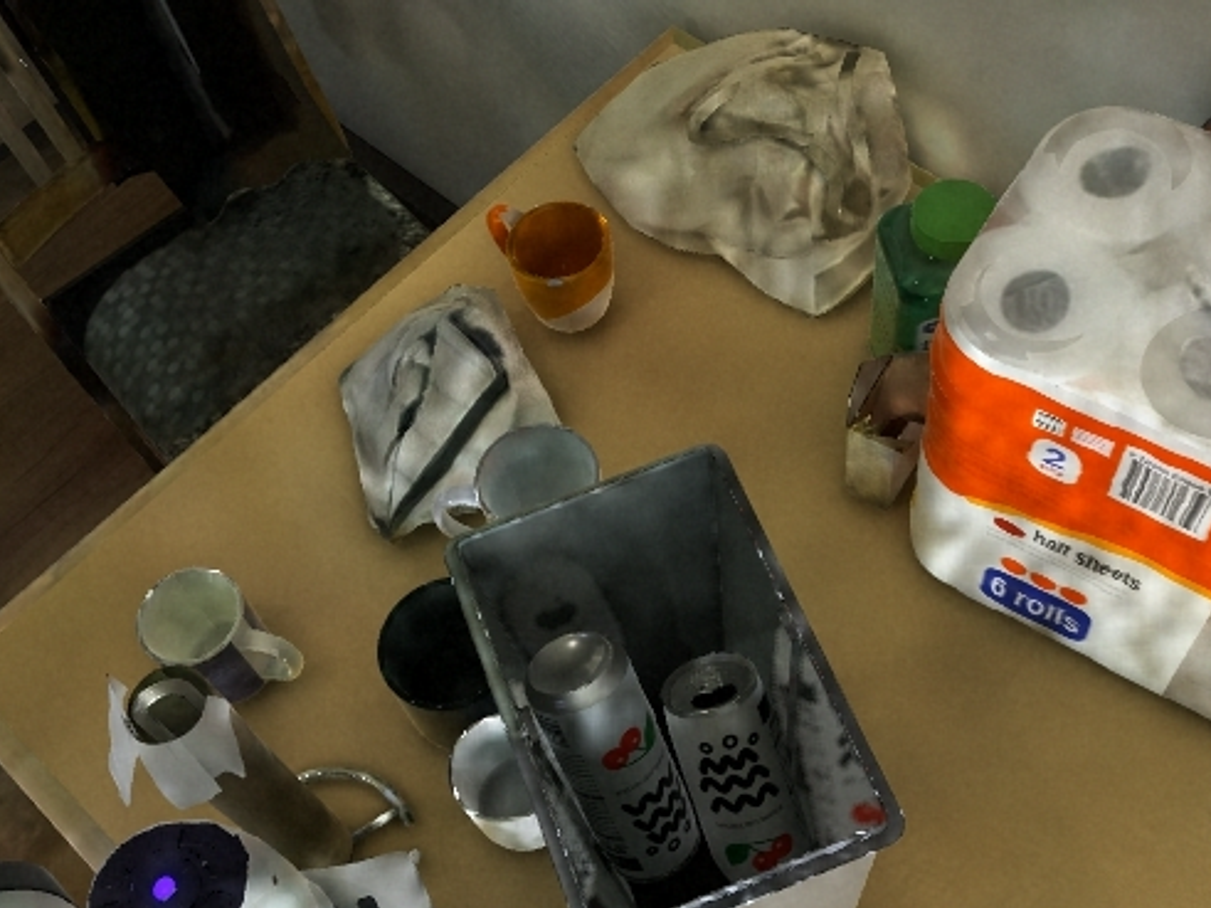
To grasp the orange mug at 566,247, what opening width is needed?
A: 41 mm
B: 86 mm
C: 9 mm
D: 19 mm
B
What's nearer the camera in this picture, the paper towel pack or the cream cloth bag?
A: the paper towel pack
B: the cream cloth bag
A
